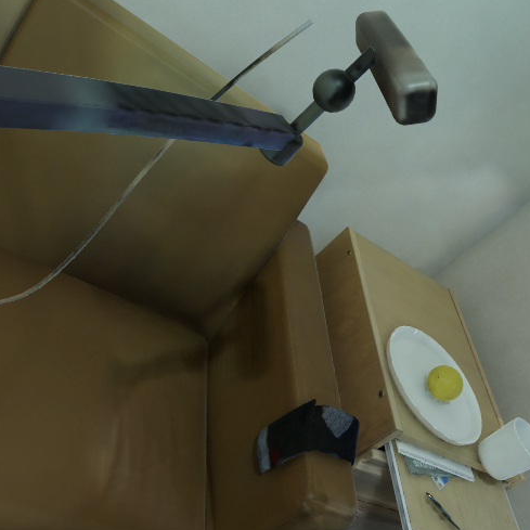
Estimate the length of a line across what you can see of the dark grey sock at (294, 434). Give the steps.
Actual size: about 16.3 cm
Edges: (258, 438), (359, 429)
Size in pixels = sqrt((359 - 258)^2 + (438 - 429)^2) = 101 px
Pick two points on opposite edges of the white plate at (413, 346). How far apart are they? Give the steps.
Actual size: about 26.3 cm
Edges: (395, 329), (471, 443)
Size in pixels = sqrt((471 - 395)^2 + (443 - 329)^2) = 137 px
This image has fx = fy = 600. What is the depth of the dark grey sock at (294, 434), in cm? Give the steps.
Distance = focal length * actual size / size in pixels = 600 * 16.3 / 101 = 96.8 cm
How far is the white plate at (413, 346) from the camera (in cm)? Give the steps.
Distance = focal length * actual size / size in pixels = 600 * 26.3 / 137 = 115.2 cm
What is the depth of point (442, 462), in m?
1.124
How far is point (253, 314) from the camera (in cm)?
119.9
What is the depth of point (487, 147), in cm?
153.5
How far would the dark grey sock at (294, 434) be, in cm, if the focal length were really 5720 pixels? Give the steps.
Distance = focal length * actual size / size in pixels = 5720 * 16.3 / 101 = 923.1 cm
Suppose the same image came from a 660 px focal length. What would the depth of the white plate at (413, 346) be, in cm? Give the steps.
Distance = focal length * actual size / size in pixels = 660 * 26.3 / 137 = 126.7 cm
